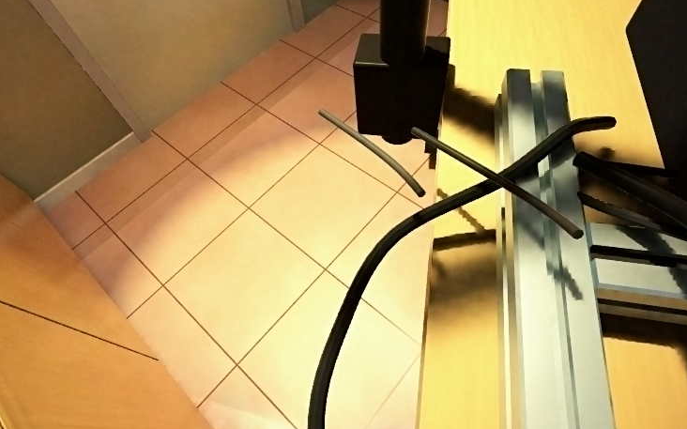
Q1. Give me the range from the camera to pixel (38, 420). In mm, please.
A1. around 420 millimetres

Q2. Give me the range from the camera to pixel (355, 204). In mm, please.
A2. around 1272 millimetres

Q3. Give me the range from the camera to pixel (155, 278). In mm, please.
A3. around 1198 millimetres

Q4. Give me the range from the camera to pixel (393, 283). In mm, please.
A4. around 1115 millimetres

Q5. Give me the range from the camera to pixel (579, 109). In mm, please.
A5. around 309 millimetres

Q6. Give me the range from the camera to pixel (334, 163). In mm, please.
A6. around 1370 millimetres

